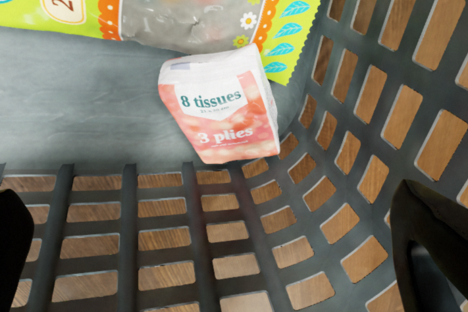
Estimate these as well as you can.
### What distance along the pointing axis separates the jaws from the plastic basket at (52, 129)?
117 mm

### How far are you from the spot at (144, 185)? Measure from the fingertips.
207 mm

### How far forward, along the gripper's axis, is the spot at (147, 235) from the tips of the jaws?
154 mm

